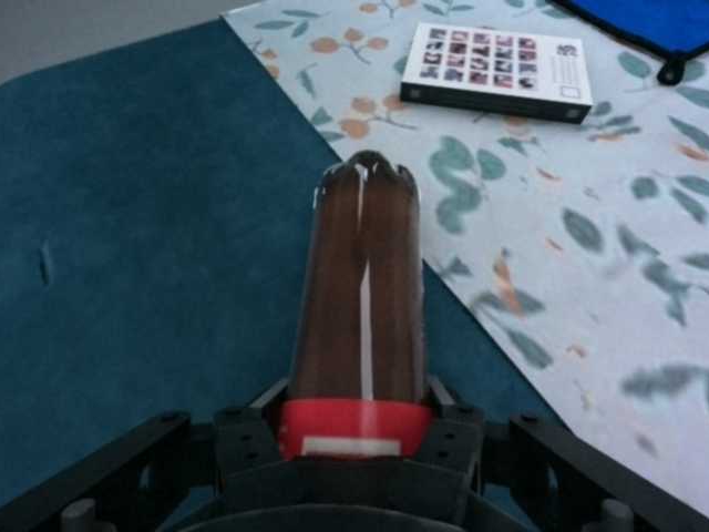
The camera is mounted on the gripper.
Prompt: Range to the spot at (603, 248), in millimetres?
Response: 192 mm

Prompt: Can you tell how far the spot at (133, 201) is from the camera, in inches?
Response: 9.0 in

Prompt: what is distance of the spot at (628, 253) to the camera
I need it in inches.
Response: 7.5 in

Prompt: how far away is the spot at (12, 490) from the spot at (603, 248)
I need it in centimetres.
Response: 32.5 cm

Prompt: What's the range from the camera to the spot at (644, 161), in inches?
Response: 8.9 in

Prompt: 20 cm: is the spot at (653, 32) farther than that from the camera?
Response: Yes

